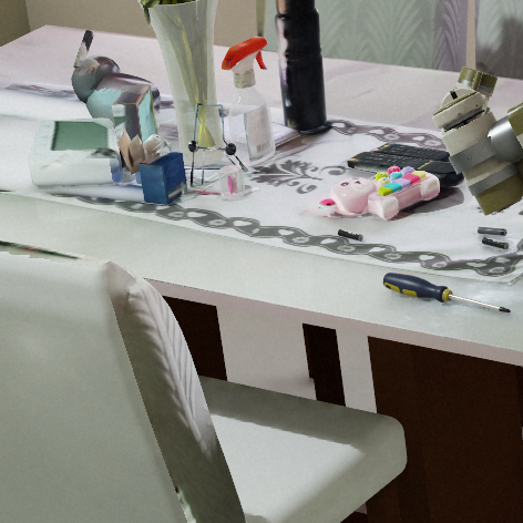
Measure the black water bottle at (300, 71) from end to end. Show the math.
Real size ~ 19.2 cm
Edge pixels: (296, 16), (306, 130)
Size in the image = sqrt((306 - 296)**2 + (130 - 16)**2) = 114 px
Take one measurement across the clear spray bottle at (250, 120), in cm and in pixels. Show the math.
Real size ~ 17.1 cm
Edge pixels: (243, 58), (255, 163)
Size in the image = sqrt((255 - 243)**2 + (163 - 58)**2) = 106 px
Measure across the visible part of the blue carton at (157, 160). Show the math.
Real size ~ 7.9 cm
Edge pixels: (130, 174), (176, 151)
Size in the image = sqrt((176 - 130)**2 + (174 - 151)**2) = 51 px
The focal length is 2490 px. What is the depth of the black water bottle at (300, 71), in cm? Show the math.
Depth = focal length * real size / size in the image = 2490 * 19.2 / 114 = 419.4 cm
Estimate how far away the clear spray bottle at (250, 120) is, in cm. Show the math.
Depth = focal length * real size / size in the image = 2490 * 17.1 / 106 = 401.7 cm
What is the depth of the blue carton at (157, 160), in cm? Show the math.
Depth = focal length * real size / size in the image = 2490 * 7.9 / 51 = 385.7 cm
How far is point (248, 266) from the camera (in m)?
3.610
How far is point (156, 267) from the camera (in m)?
3.645
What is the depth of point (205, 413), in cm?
333.2
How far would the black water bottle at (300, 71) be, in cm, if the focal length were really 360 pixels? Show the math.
Depth = focal length * real size / size in the image = 360 * 19.2 / 114 = 60.6 cm
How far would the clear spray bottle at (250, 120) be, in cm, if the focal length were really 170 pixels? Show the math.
Depth = focal length * real size / size in the image = 170 * 17.1 / 106 = 27.4 cm
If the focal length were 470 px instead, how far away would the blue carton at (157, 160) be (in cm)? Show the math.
Depth = focal length * real size / size in the image = 470 * 7.9 / 51 = 72.8 cm
